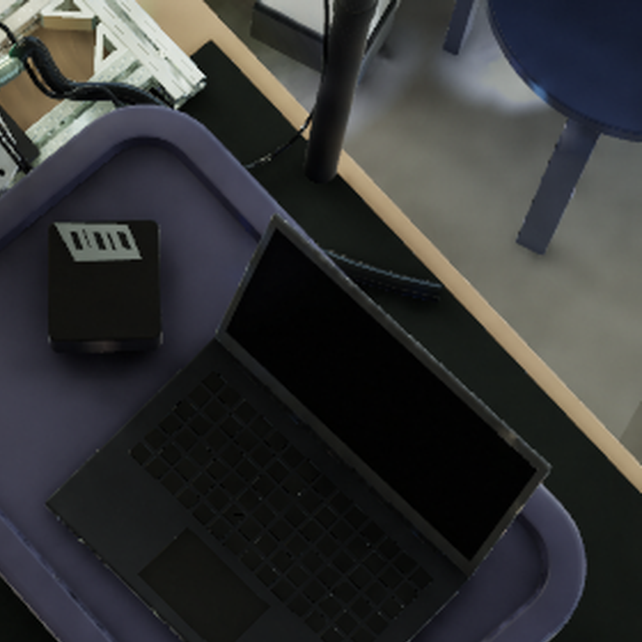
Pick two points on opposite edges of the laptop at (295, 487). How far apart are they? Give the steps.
Actual span ≈ 30.6 cm
Opposite edges: (174, 375), (435, 616)
Span in the image = √((435 − 174)² + (616 − 375)²) = 355 px
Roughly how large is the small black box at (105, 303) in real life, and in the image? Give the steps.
Actual span ≈ 11.5 cm
Opposite edges: (105, 220), (105, 350)
Span in the image = 350 − 220 = 130 px
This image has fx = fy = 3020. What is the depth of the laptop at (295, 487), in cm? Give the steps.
Depth = focal length × actual span ÷ span in the image = 3020 × 30.6 ÷ 355 = 260.3 cm
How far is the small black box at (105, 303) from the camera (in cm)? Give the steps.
Depth = focal length × actual span ÷ span in the image = 3020 × 11.5 ÷ 130 = 267.2 cm
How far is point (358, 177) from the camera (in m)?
2.915
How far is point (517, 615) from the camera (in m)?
2.564
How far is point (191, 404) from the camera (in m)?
2.623
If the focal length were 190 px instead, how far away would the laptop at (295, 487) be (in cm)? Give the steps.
Depth = focal length × actual span ÷ span in the image = 190 × 30.6 ÷ 355 = 16.4 cm
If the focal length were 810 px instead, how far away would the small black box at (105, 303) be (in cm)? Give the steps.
Depth = focal length × actual span ÷ span in the image = 810 × 11.5 ÷ 130 = 71.7 cm
